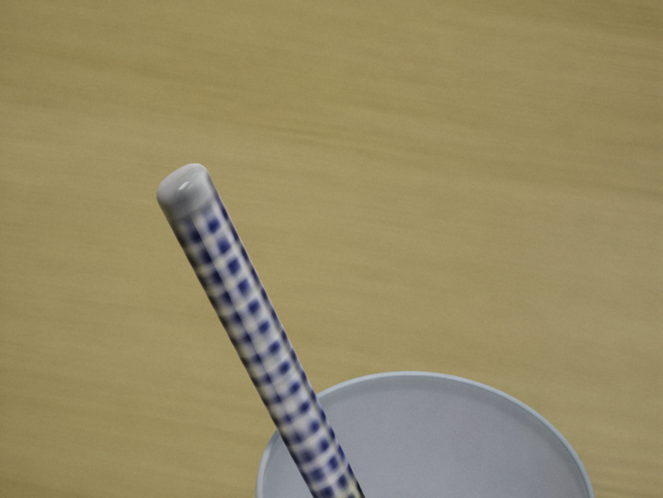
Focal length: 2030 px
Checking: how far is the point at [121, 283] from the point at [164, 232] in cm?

2.8 centimetres

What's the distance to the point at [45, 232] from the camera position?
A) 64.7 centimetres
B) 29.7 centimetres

A

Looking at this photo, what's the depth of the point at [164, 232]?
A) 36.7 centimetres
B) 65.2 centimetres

B

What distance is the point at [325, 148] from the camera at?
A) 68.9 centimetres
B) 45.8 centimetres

A

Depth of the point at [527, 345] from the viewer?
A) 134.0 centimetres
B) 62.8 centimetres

B

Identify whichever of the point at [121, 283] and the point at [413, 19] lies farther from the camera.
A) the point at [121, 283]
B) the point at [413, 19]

B

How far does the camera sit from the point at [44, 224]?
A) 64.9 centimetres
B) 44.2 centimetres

A

